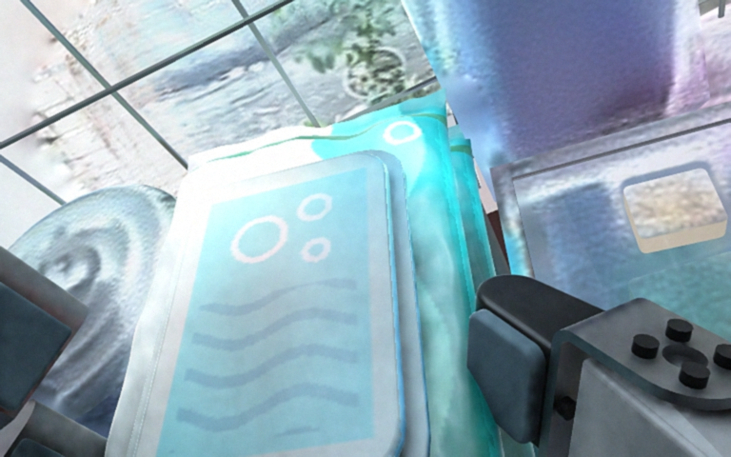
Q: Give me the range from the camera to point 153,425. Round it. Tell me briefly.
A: Roughly 5 inches from the viewpoint.
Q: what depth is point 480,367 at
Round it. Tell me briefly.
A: Looks like 5 inches.
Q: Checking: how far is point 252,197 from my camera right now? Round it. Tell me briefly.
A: Roughly 7 inches from the viewpoint.
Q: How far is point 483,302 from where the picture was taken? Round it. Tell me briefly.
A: Close to 5 inches.
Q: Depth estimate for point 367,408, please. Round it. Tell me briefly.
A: Its depth is about 5 inches.
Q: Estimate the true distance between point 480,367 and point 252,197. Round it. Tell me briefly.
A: About 3 inches, straight-line.
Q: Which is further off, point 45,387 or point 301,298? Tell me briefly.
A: Point 45,387 lies farther out.
